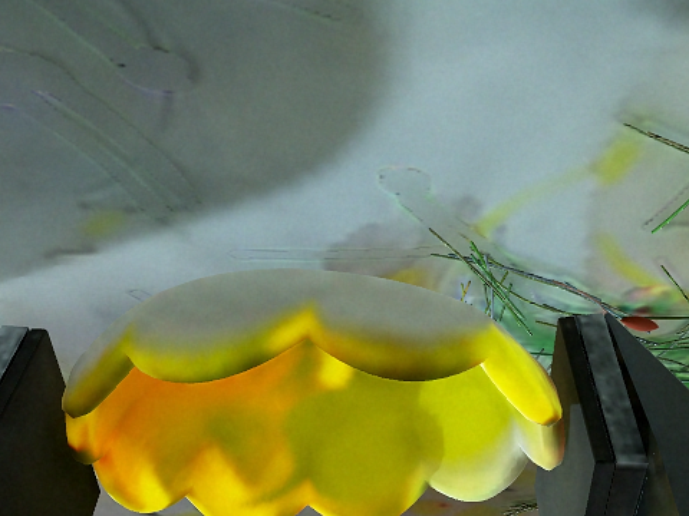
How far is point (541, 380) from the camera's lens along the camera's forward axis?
3.32 inches

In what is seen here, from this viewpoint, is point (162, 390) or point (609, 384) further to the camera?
point (162, 390)

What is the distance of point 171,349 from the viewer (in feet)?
0.256

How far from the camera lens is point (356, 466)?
0.119m

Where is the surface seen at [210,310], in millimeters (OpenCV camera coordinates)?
(-12, 5, 80)

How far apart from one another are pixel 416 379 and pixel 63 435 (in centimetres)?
4.3

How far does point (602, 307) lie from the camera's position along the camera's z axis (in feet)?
0.546

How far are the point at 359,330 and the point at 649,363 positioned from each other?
31mm

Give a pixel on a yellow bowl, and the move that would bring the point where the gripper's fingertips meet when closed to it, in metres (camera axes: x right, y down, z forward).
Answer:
(439, 386), offset (0.015, 0.000, 0.009)

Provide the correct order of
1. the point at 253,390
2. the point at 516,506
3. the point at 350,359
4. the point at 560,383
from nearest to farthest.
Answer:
the point at 350,359 → the point at 560,383 → the point at 253,390 → the point at 516,506

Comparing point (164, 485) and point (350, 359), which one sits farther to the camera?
point (164, 485)

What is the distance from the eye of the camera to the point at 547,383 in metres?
0.087

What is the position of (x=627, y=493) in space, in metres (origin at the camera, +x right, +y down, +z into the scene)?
(0.026, 0.022, 0.083)

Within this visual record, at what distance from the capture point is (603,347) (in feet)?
0.303

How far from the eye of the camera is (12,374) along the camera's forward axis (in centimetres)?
8.9

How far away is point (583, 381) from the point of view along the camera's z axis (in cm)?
8.9

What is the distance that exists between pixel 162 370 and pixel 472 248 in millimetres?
85
